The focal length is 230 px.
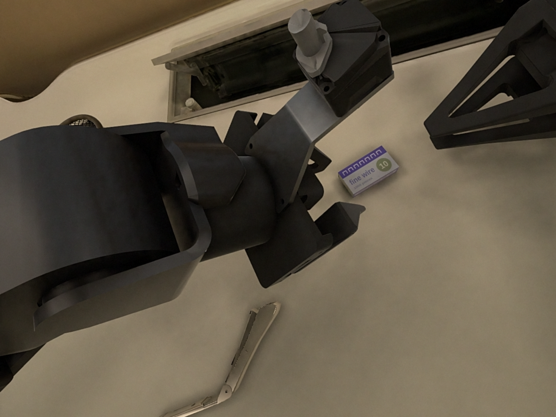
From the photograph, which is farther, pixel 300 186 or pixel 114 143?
pixel 300 186

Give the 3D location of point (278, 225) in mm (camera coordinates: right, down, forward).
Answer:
(0, 10, 131)

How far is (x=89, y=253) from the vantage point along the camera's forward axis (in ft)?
0.224

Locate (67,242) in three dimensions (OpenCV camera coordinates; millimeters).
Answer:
(-62, 10, 68)

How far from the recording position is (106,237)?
0.073 metres

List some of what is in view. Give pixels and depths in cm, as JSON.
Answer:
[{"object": "silver stapler", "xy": [259, 321], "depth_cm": 22.6}, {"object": "cable tray", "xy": [177, 54], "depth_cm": 29.0}]

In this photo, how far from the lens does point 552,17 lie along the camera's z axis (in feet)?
0.412

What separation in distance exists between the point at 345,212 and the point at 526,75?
18.2cm

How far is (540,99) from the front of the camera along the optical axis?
13.1 centimetres

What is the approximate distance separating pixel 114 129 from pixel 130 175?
0.091 ft

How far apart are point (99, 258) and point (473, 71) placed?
231 millimetres

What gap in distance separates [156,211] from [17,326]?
0.061 metres

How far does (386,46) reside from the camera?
7.2 centimetres

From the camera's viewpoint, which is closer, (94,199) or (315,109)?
(94,199)

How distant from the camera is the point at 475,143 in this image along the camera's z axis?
0.187m

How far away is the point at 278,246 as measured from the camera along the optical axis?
13.4 centimetres

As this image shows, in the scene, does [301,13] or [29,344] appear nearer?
[301,13]

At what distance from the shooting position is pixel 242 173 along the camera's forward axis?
10.9cm
